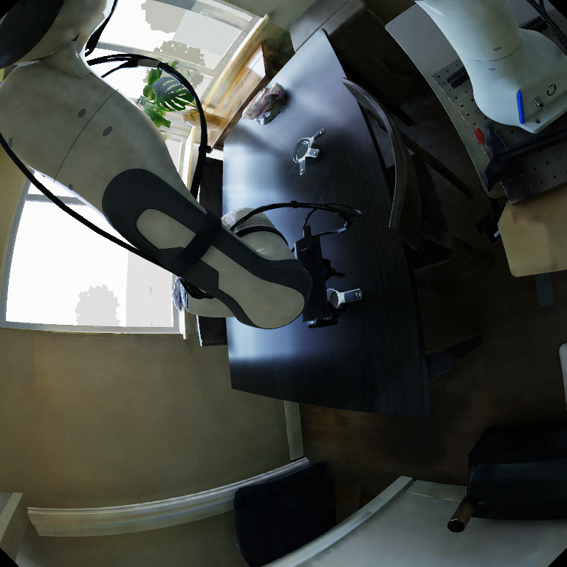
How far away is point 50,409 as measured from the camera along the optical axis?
37.52 inches

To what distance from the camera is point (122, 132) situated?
166 mm

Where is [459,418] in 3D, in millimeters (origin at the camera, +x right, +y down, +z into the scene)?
(836, 640, 963)

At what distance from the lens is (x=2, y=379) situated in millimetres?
807

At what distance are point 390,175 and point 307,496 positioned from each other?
1.97 metres

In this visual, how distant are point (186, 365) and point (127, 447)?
65.4 cm

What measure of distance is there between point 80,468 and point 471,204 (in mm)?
2480

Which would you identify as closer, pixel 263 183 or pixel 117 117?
pixel 117 117

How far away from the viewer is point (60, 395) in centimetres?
101.8

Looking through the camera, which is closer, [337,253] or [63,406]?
[337,253]

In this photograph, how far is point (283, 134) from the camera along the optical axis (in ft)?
3.07

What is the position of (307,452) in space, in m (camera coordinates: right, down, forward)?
(0.187, 1.318, 1.786)

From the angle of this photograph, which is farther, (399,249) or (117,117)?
(399,249)

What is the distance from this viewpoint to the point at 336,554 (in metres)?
0.63

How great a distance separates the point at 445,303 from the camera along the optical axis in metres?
1.11

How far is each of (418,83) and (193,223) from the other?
163.3 centimetres

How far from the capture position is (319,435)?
170.8 centimetres
